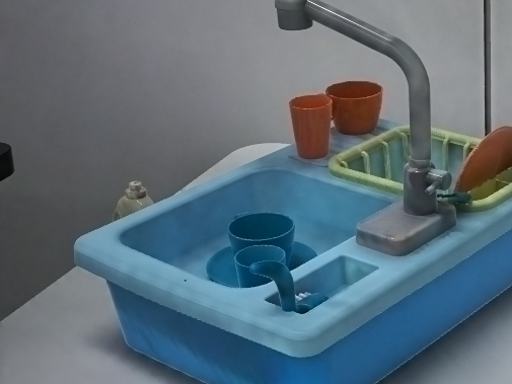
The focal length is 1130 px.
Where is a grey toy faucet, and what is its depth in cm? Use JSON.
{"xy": [411, 213], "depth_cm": 92.8}
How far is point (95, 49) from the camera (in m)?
1.477
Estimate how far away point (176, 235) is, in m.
1.004
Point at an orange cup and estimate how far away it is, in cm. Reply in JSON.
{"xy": [365, 99], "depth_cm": 112.2}
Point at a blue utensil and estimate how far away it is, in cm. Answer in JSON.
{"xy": [294, 304], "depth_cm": 81.4}
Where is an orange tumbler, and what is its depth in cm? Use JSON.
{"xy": [314, 125], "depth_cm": 106.8}
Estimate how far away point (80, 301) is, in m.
1.042
